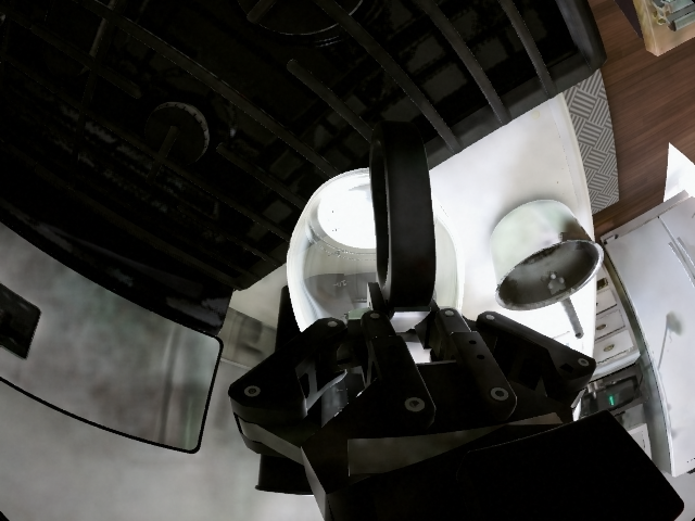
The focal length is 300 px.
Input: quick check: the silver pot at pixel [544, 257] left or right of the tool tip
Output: For the silver pot at pixel [544, 257], it's right.
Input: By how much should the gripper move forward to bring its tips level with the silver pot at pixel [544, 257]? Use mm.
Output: Roughly 204 millimetres ahead of the tips.
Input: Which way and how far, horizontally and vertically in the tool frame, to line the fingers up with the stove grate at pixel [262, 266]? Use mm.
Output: Shift 135 millimetres left and 52 millimetres down.
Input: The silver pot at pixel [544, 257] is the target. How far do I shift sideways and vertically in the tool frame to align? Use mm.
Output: It's 277 millimetres right and 40 millimetres down.
